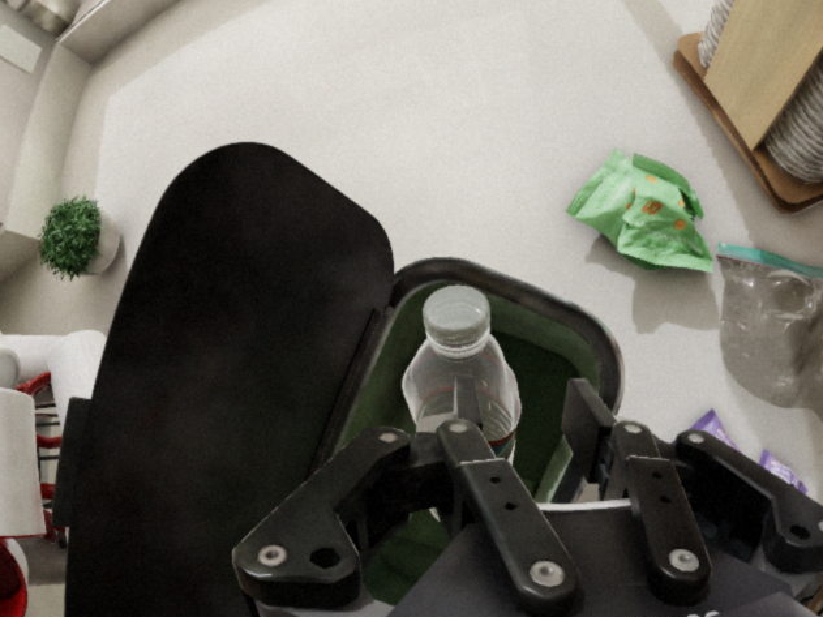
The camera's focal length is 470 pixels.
the green snack packet at <669, 195> relative offset (hand frame) (cm): right: 16.7; up: 8.4; forward: 22.1
the clear plastic bag at <794, 329> lateral displacement from the gripper axis (cm): right: 26.4
the spot at <543, 137> L-R distance from jaws (cm): right: 7.5
